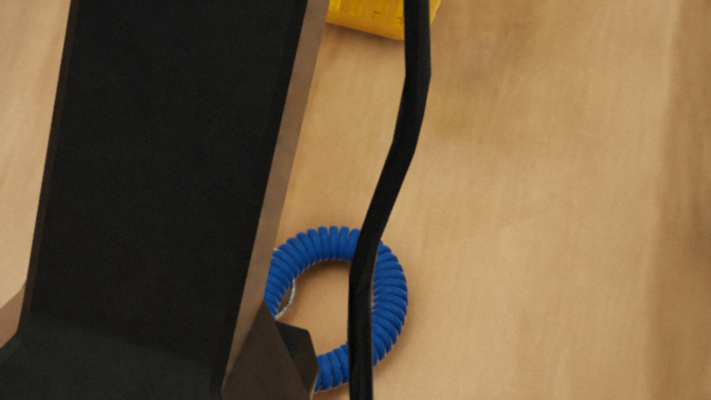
Prompt: Which one's nearer, pixel (293, 44) or pixel (618, 54)?
Response: pixel (293, 44)

Prompt: what is distance of pixel (224, 131) to the camera
Response: 0.364 metres

Prompt: Which one is deeper in the image, pixel (151, 236) or pixel (538, 138)?
Response: pixel (538, 138)

